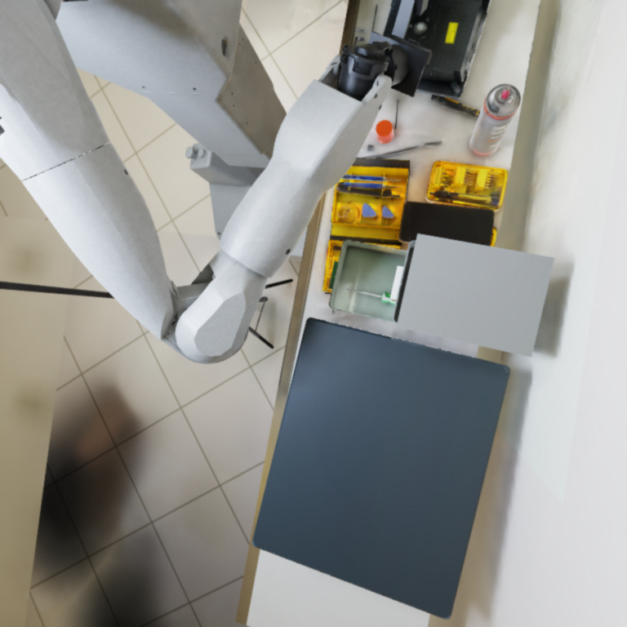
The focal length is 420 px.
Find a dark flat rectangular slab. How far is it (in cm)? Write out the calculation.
Position in the image: (402, 444)
Edges: (350, 583), (409, 341)
Apparent span = sqrt((409 - 350)^2 + (583 - 341)^2) = 249 px
Physical span: about 42.0 cm
Depth = focal length * physical span / apparent span = 420 * 42.0 / 249 = 70.8 cm
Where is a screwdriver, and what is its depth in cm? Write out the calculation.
Position in the image: (488, 199)
Edges: (429, 193), (498, 202)
Apparent span = sqrt((498 - 429)^2 + (202 - 193)^2) = 70 px
Physical span: about 12.9 cm
Depth = focal length * physical span / apparent span = 420 * 12.9 / 70 = 77.4 cm
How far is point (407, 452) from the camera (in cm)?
69.8
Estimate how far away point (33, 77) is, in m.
0.436
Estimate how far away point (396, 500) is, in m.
0.698
